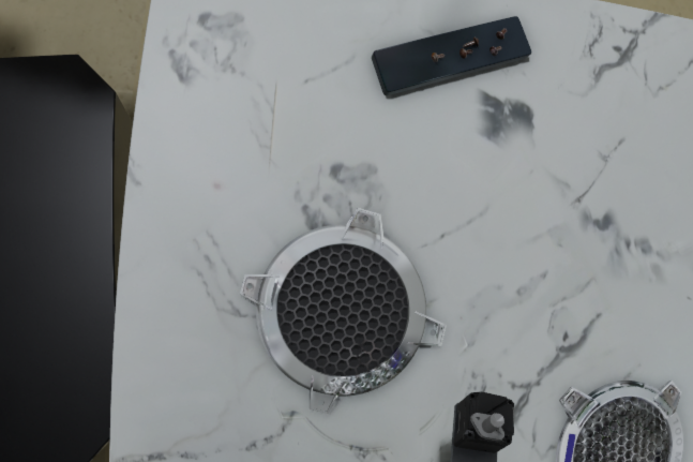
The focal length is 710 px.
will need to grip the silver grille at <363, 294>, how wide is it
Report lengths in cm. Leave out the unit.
11.5
